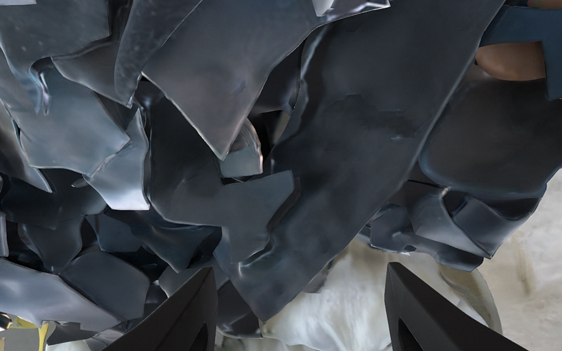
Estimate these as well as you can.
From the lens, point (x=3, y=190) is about 27.1 centimetres away.
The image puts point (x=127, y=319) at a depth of 35.9 centimetres.
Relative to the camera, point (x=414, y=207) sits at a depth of 20.5 centimetres.
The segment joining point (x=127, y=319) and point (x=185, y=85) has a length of 28.2 centimetres.
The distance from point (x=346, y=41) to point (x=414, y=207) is 9.7 centimetres.
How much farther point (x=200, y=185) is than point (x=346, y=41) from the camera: 4.6 centimetres.
